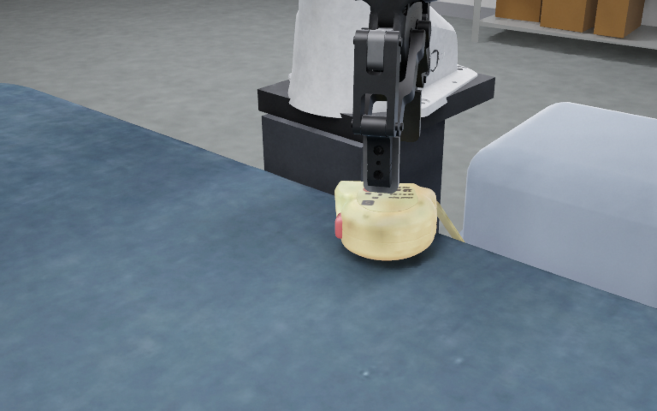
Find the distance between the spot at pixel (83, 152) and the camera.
About 28.6in.
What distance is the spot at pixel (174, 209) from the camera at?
About 24.2in.
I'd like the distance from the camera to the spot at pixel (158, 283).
About 20.2in.
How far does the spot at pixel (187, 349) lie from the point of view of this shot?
About 17.6in.
